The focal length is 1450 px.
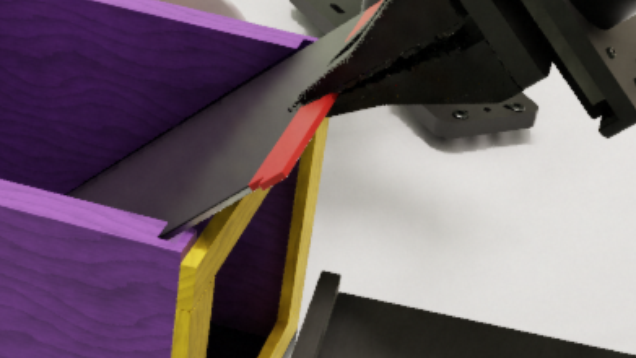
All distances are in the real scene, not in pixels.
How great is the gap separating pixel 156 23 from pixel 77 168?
79 mm

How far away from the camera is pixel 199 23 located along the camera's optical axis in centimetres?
56.4

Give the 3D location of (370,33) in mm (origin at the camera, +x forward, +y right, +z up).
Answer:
(433, 16, 44)

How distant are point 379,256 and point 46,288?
0.290 m

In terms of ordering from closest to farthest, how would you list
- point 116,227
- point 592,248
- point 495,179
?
point 116,227 → point 592,248 → point 495,179

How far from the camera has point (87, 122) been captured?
0.596 metres

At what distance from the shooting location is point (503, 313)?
2.229ft

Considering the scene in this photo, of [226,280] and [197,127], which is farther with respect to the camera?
[226,280]

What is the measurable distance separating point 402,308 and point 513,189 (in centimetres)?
30.6

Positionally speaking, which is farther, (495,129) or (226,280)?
(495,129)

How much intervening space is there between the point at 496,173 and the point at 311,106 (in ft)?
1.169

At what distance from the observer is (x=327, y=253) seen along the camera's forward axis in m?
0.705

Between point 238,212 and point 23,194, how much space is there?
0.067 m

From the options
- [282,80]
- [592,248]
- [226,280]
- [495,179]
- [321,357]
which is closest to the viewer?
[321,357]

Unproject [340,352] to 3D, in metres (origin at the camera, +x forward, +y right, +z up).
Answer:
(0.465, 0.007, -0.056)

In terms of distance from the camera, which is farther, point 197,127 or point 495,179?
point 495,179

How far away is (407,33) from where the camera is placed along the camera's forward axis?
0.425m

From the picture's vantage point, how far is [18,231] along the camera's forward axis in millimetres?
435

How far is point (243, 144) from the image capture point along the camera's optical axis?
1.559ft

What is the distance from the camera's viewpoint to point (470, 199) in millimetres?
769

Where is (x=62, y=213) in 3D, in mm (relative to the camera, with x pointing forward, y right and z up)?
(432, -76, -10)

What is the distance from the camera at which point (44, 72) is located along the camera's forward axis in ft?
1.938

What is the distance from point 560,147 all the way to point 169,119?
0.321m
